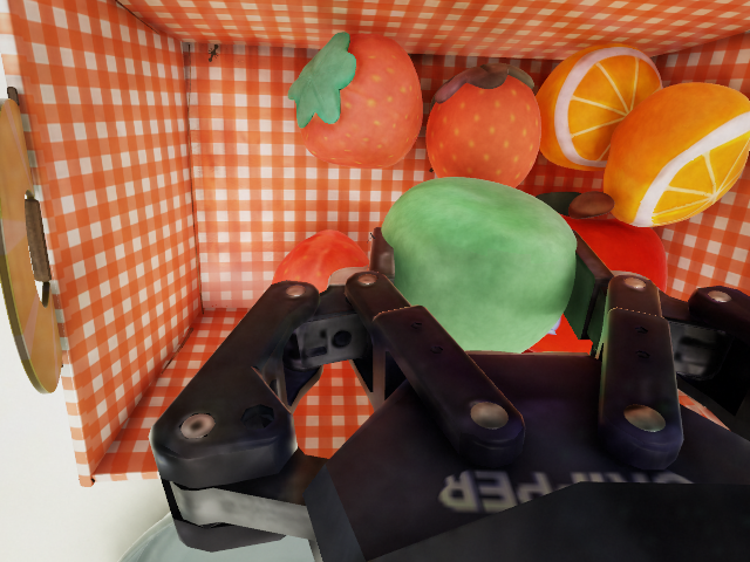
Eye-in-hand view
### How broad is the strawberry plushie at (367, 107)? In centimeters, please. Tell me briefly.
roughly 5.3 cm

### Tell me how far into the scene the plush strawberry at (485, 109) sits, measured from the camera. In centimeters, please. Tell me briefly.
Depth: 19.2 cm.

